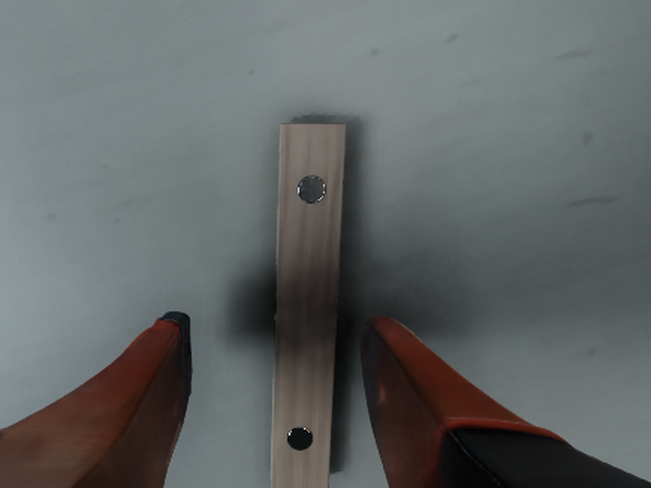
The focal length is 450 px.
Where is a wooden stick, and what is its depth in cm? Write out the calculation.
Pixel: (313, 288)
Edges: (275, 306), (336, 308)
Size in pixels = √((336 − 275)² + (308 − 306)²) = 61 px
Physical size ≈ 1.7 cm
Depth = focal length × physical size / size in pixels = 450 × 1.7 / 61 = 12.5 cm
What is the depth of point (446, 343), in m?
0.14
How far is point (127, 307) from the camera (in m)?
0.13
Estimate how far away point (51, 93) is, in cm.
12.4
